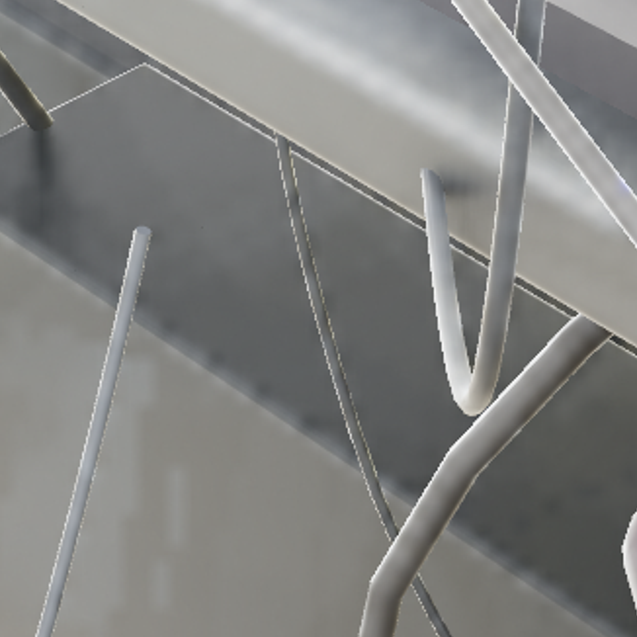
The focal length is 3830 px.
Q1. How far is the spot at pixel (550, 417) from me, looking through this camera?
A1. 1043mm

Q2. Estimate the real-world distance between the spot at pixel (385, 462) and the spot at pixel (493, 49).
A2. 532mm

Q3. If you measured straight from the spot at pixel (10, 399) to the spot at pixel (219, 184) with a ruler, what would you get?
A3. 99mm

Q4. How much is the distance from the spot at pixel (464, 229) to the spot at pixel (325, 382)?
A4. 386mm

